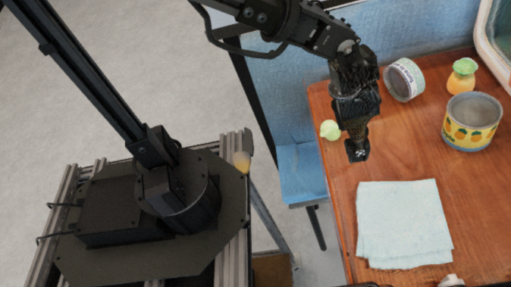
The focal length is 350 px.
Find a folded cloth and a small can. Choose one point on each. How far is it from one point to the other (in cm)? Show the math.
Folded cloth: at (405, 207), depth ≈ 47.2 cm
Small can: at (398, 74), depth ≈ 55.6 cm
Gap across the image ≈ 19.6 cm
Depth gap = 55.6 - 47.2 = 8.4 cm
Total distance = √(gap across the image² + depth gap²) = √(19.6² + 8.4²) = 21.3 cm
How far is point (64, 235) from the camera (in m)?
0.52
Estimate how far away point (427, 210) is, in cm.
46.2
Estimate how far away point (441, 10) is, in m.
0.62
